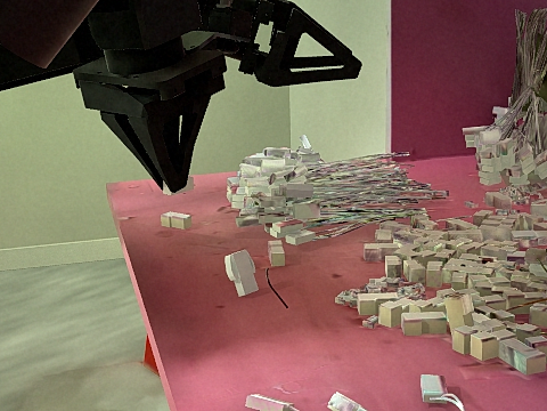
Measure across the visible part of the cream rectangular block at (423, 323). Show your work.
True size ≈ 2.6 cm
Opposite edges: (401, 323), (446, 323)
Size in pixels = 446 - 401 = 45 px
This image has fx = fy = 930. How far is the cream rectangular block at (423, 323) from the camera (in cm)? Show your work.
Depth = focal length * true size / size in pixels = 930 * 2.6 / 45 = 53.7 cm
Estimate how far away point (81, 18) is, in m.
0.35
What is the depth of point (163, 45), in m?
0.64
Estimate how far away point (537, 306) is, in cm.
54.1
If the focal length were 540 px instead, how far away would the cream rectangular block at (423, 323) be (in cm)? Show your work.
Depth = focal length * true size / size in pixels = 540 * 2.6 / 45 = 31.2 cm
